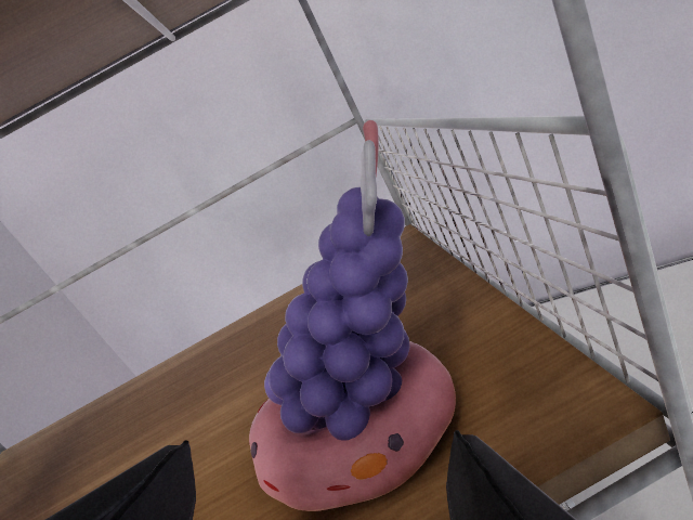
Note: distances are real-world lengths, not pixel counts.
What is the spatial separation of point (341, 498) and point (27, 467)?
0.214m

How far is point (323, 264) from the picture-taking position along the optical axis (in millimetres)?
109

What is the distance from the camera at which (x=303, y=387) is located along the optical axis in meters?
0.114

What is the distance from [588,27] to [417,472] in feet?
0.355

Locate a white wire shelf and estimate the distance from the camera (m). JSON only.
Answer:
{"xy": [592, 428], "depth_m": 0.107}

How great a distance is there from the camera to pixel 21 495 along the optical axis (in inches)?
8.43

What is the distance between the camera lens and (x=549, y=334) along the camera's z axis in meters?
0.140

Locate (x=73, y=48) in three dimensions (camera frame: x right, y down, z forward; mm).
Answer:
(-105, -81, 170)

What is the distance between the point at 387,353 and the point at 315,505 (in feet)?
0.147

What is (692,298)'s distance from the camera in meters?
0.447

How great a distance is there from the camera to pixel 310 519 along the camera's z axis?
0.124 m

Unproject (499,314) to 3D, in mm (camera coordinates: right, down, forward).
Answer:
(55, 20, 160)

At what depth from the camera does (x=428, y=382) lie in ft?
0.401

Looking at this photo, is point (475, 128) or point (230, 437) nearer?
point (475, 128)

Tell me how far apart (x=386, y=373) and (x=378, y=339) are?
0.010 m

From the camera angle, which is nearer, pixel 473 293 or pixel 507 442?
pixel 507 442

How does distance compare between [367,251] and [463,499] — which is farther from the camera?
[367,251]

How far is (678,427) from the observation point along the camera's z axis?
9.3 cm
